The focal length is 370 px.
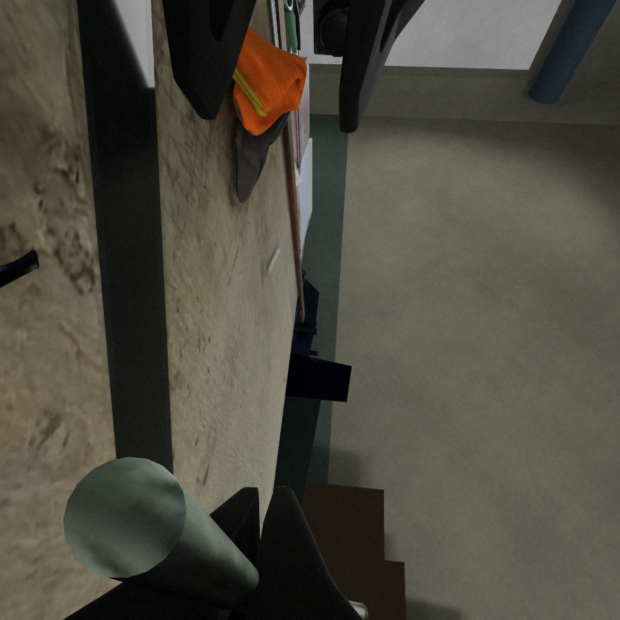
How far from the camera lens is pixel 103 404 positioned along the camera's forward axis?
0.708 feet

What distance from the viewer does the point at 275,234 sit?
78.1 centimetres

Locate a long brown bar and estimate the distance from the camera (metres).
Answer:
(292, 189), 0.897 metres

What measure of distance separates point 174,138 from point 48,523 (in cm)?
25.6

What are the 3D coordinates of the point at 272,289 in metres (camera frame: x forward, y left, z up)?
(0.790, 0.079, 0.043)

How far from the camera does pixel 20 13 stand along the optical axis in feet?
0.474

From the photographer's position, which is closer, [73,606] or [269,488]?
[73,606]

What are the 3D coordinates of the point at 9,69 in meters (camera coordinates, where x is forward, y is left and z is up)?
(0.141, 0.114, 0.091)

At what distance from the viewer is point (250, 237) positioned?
553mm

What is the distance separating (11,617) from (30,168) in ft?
0.626

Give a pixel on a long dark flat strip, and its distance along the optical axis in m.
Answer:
(118, 141), 0.205 m

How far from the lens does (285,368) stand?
44.27 inches

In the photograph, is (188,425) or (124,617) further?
(188,425)

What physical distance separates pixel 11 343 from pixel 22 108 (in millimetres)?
94

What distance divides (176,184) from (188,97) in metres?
0.237

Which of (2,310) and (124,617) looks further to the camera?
(2,310)

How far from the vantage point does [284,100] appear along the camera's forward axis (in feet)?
1.329

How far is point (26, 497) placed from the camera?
6.44 inches

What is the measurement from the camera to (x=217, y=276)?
41.1 cm
